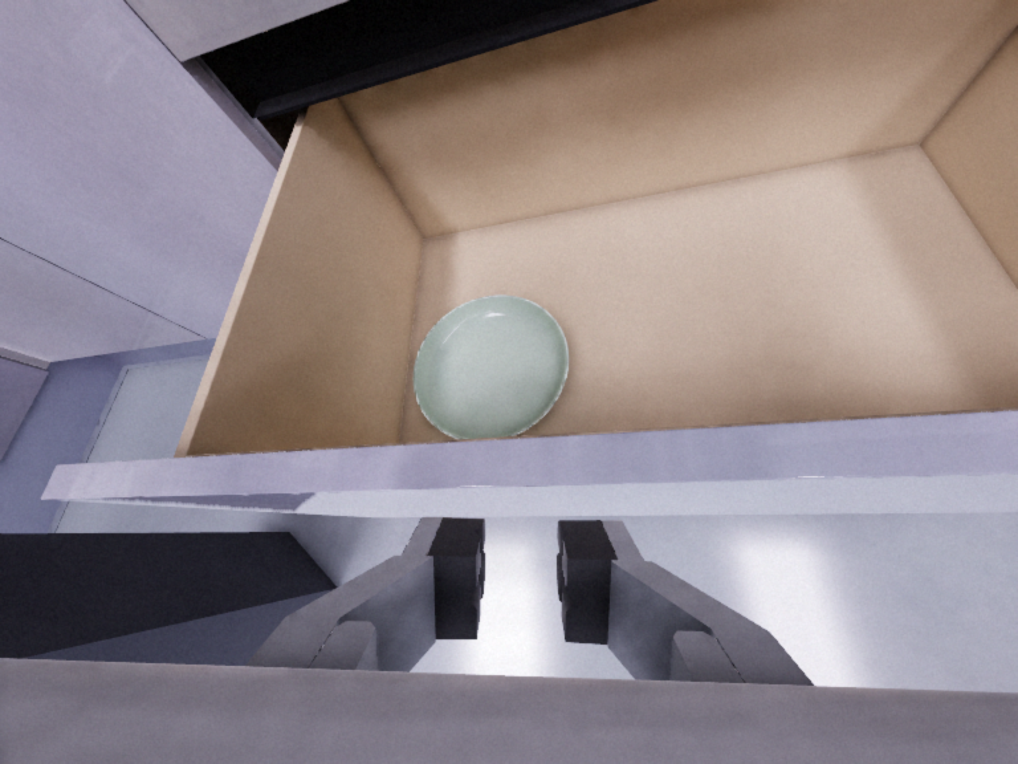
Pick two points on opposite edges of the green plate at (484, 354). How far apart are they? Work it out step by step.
Physical size ≈ 19.9 cm
Edges: (413, 366), (568, 366)
Size in the image = 568 − 413 = 155 px
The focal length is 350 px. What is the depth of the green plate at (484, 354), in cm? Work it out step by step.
Depth = focal length × physical size / size in the image = 350 × 19.9 / 155 = 44.9 cm
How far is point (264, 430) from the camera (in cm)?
26.7
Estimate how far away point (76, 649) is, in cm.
27.7
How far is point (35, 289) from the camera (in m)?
0.52
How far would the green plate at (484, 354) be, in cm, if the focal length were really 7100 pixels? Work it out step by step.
Depth = focal length × physical size / size in the image = 7100 × 19.9 / 155 = 911.5 cm
